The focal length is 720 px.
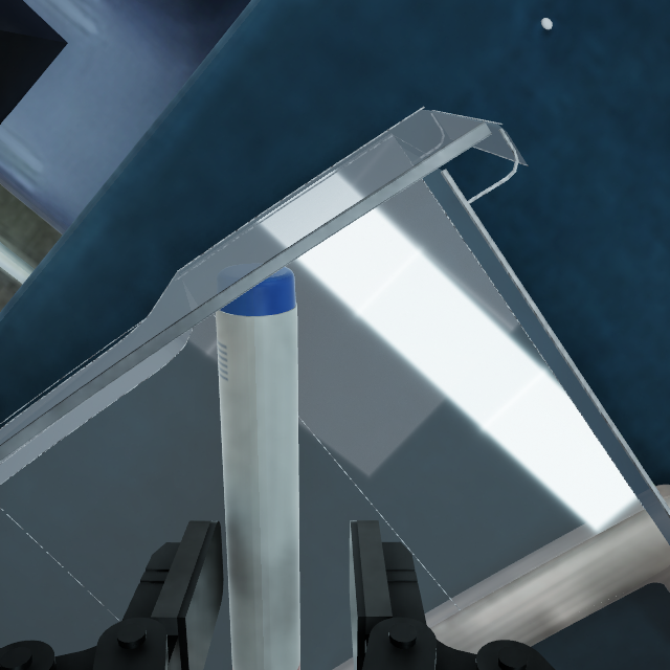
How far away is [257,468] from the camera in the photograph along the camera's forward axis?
0.16 m

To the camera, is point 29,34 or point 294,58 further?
point 29,34

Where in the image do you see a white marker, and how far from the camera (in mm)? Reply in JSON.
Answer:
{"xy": [262, 554], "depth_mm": 169}

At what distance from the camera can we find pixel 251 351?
15.3cm

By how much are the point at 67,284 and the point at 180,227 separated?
0.03m

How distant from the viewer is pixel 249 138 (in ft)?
0.54

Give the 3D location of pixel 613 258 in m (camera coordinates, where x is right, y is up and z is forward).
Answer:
(0.069, 0.019, 0.177)

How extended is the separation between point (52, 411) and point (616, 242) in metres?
0.13

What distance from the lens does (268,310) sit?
0.15m

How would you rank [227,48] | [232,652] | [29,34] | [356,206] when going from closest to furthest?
[356,206] < [227,48] < [232,652] < [29,34]

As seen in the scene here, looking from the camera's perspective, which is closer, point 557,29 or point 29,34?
point 557,29

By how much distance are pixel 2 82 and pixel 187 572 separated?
1.209 feet

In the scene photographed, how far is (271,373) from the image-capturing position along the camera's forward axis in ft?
0.51

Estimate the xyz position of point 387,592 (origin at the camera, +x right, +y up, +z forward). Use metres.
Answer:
(0.010, -0.051, 0.142)

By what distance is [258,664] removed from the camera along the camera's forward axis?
180 millimetres

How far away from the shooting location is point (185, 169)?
16.5 cm

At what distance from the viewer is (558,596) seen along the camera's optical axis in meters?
0.20

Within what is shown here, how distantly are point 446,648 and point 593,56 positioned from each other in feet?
0.42
